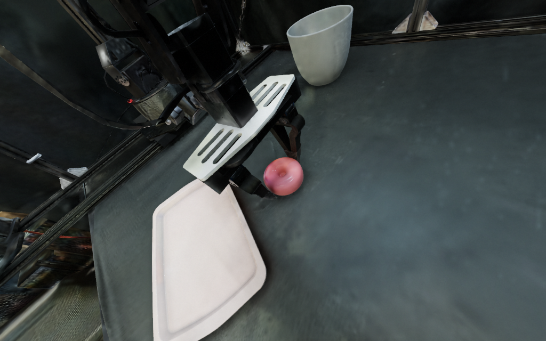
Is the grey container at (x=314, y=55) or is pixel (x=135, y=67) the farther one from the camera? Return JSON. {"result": "pixel (x=135, y=67)"}
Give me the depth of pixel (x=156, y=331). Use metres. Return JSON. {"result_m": 0.194}
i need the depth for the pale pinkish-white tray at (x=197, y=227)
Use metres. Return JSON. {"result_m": 0.271}
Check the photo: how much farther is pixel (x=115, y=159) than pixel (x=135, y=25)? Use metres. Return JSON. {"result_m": 0.432}
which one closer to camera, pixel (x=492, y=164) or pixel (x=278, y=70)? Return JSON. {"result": "pixel (x=492, y=164)"}
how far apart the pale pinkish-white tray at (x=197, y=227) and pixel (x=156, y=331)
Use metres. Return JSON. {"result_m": 0.121}
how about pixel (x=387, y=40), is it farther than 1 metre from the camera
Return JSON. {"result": false}
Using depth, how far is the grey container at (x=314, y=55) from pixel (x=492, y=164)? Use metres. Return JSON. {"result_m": 0.302}
